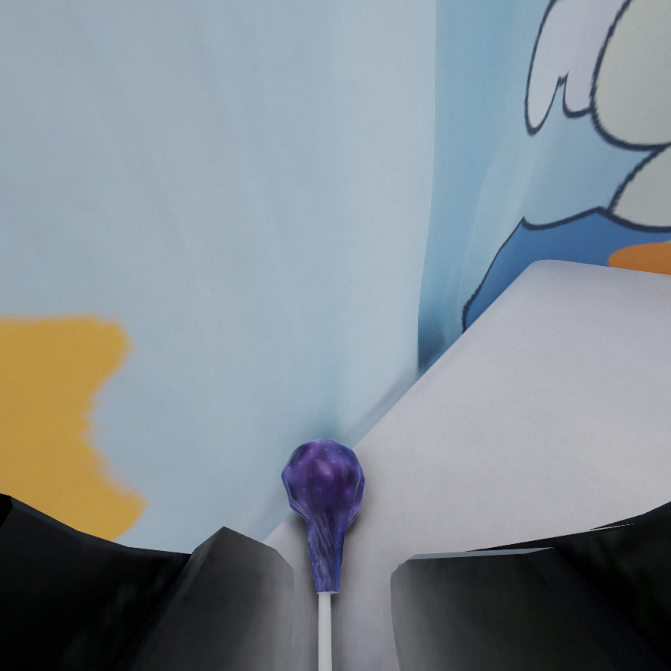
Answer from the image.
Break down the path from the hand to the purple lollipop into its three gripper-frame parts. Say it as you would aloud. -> left eight millimetres, up three millimetres and forward twenty-eight millimetres
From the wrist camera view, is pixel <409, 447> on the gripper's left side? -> no
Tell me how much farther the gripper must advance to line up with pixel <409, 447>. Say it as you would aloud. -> fifty-nine millimetres
